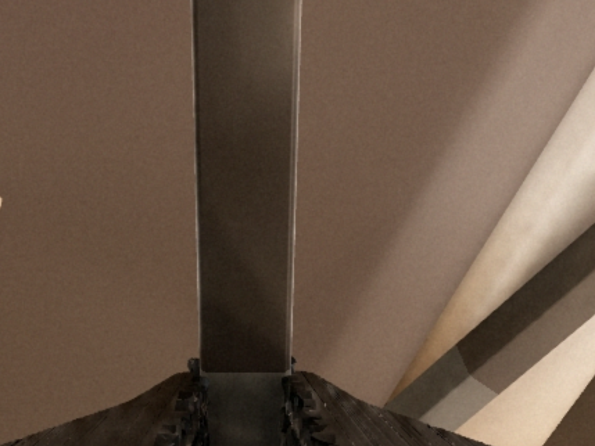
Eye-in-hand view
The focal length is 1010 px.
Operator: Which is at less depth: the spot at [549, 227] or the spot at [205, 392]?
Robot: The spot at [205, 392]
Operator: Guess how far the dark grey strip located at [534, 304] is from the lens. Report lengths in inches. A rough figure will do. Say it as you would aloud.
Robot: Eleven inches
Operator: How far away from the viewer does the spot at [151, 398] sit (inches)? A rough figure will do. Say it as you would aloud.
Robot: Five inches
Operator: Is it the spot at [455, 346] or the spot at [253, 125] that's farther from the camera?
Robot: The spot at [455, 346]
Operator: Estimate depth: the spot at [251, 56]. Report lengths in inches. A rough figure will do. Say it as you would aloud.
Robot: Five inches
